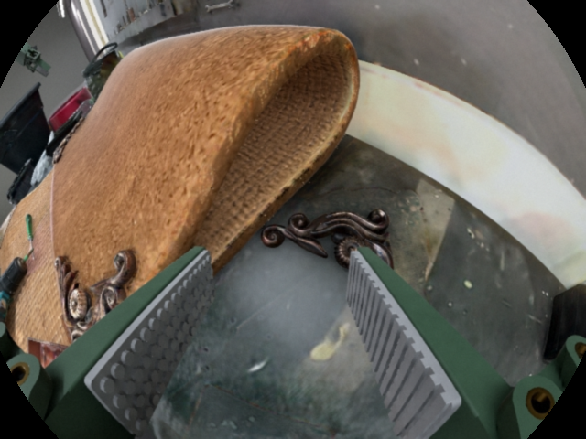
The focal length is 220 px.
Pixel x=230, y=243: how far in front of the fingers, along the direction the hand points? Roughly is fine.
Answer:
Around 11 centimetres forward.
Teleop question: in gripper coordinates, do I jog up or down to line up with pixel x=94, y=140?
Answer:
It's up in the gripper's frame.
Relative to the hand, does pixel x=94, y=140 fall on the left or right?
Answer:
I'm going with left.
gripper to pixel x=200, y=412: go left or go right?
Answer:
Left for pixel x=200, y=412.
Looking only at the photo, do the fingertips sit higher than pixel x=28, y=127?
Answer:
No.
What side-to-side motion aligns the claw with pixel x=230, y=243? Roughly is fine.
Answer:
Close to 5 centimetres to the left.
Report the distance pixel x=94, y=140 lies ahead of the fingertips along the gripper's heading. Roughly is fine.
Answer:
Pixel x=94, y=140: 21 centimetres.
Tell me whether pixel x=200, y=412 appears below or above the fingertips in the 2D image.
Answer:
Pixel x=200, y=412 appears below the fingertips in the 2D image.
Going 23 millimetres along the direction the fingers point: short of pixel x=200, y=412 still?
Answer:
No
